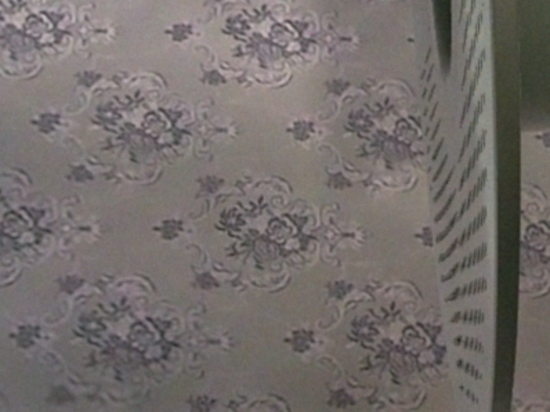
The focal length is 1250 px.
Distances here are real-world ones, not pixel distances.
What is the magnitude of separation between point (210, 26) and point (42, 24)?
0.088 metres

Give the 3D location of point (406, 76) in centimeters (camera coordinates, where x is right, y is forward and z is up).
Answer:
(6.9, 66.0, 6.8)

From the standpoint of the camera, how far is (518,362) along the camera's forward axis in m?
0.590

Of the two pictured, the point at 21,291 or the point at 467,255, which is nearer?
the point at 467,255

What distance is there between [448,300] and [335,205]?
35.6cm

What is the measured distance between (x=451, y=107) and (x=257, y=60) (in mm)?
439

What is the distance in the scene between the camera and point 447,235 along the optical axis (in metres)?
0.262

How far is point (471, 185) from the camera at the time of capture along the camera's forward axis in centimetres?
19.0

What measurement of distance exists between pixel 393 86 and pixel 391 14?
45mm

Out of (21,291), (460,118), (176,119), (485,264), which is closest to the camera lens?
(485,264)

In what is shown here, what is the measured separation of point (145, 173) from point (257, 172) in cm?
5.6

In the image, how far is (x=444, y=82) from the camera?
244 millimetres

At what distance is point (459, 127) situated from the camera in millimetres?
211

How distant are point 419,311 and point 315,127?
0.112 metres

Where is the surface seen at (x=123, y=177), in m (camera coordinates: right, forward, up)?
(-0.075, 0.629, 0.014)

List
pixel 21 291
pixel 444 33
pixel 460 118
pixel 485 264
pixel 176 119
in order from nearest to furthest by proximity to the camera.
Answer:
pixel 485 264 < pixel 460 118 < pixel 444 33 < pixel 21 291 < pixel 176 119

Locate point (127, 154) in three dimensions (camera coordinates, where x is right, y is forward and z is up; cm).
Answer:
(-7.4, 63.5, 2.6)

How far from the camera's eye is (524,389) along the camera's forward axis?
584 millimetres

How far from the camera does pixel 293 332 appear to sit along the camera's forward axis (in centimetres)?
59.4

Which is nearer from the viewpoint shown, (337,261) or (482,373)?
(482,373)

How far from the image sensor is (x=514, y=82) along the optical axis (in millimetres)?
143

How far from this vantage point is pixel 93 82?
654 mm

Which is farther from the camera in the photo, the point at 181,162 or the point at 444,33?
the point at 181,162
